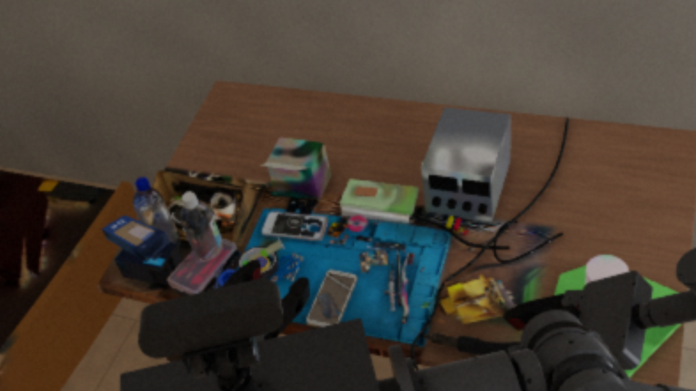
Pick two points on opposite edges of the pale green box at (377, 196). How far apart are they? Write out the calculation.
Real size ≈ 17.3 cm
Edges: (343, 192), (415, 201)
Apparent size = √((415 − 343)² + (201 − 192)²) = 73 px
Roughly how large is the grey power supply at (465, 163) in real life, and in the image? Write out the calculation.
Real size ≈ 28.9 cm
Edges: (458, 231), (471, 109)
Apparent size = √((471 − 458)² + (231 − 109)²) = 123 px
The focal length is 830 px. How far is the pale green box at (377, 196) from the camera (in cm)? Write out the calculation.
Depth = focal length × real size ÷ apparent size = 830 × 17.3 ÷ 73 = 196.7 cm
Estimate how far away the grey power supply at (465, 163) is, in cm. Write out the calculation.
Depth = focal length × real size ÷ apparent size = 830 × 28.9 ÷ 123 = 195.0 cm
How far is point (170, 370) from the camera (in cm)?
105.4
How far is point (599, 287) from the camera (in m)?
1.480
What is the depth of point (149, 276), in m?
1.946
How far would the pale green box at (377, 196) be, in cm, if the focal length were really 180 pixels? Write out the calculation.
Depth = focal length × real size ÷ apparent size = 180 × 17.3 ÷ 73 = 42.7 cm
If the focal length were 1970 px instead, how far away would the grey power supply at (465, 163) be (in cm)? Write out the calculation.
Depth = focal length × real size ÷ apparent size = 1970 × 28.9 ÷ 123 = 462.9 cm
